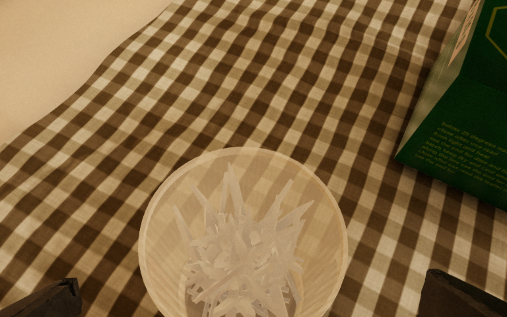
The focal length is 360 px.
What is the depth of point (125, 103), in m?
0.253
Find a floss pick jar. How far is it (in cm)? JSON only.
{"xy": [190, 258], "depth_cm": 10.8}
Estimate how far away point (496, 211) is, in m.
0.212
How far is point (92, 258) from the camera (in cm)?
19.3
